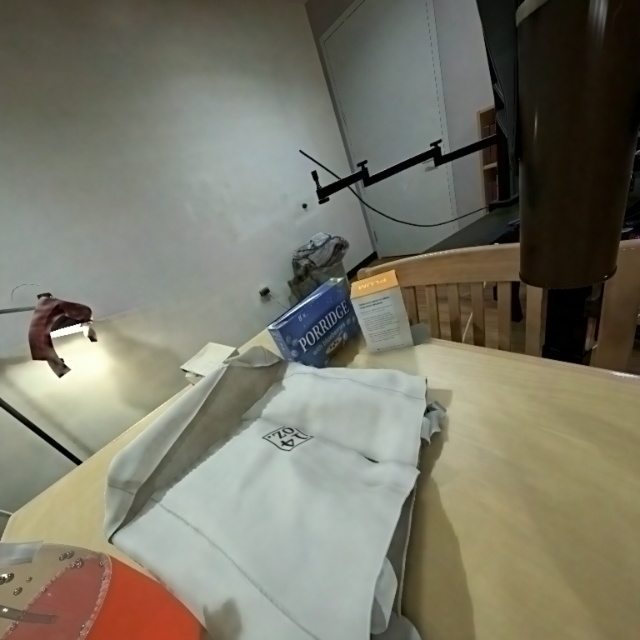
Between the wooden chair at (x=467, y=261) and pixel (x=567, y=520), the distance is 40.9 centimeters.
From the lens, pixel (x=632, y=557) is about 19.0 centimeters away.
In this photo, of the tea carton at (x=384, y=336) and the white bag at (x=302, y=516), the more distant one is the tea carton.
Going straight from pixel (x=632, y=557) to the tea carton at (x=384, y=336) covers 34.1 centimeters.
When the wooden chair at (x=467, y=261) and pixel (x=565, y=252) are compared by distance to the camera, the closer is pixel (x=565, y=252).
